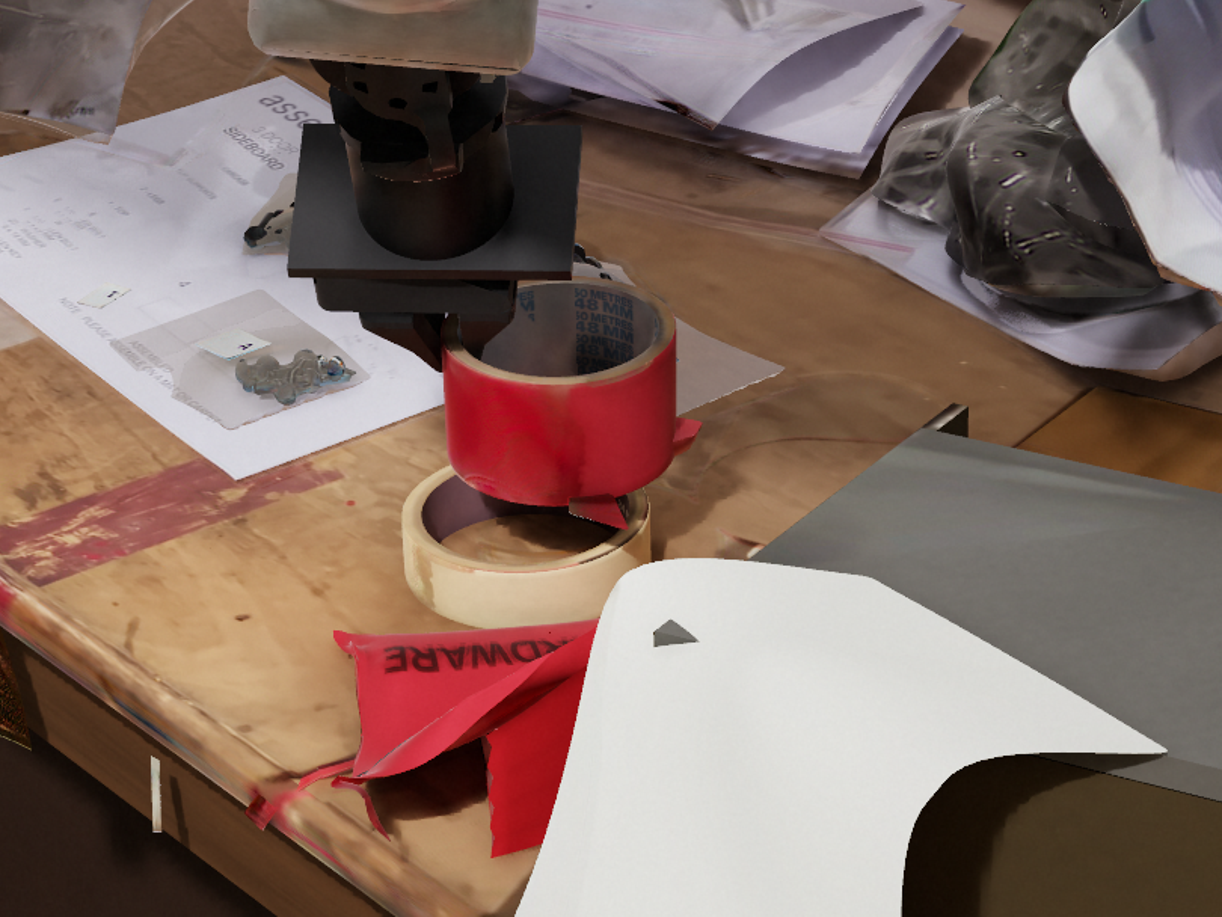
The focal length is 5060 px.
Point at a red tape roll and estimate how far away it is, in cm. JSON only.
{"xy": [610, 415], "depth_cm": 185.7}
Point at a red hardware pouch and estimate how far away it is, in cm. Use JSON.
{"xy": [444, 686], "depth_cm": 181.4}
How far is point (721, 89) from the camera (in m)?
2.21
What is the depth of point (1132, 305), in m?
2.06
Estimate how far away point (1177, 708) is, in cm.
162.5
